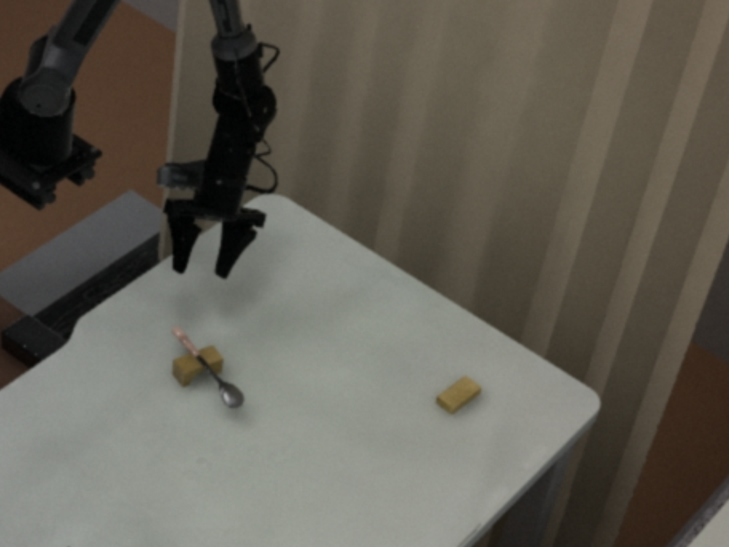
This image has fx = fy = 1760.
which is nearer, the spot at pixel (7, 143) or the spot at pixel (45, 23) spot at pixel (7, 143)
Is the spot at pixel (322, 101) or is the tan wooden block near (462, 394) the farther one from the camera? spot at pixel (322, 101)
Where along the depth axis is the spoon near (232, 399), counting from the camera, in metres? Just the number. 2.19
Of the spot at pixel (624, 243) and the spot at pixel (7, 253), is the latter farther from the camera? Yes.
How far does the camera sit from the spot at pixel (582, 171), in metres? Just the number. 2.40
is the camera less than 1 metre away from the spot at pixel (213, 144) No.
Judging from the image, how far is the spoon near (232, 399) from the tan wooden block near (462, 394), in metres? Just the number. 0.30
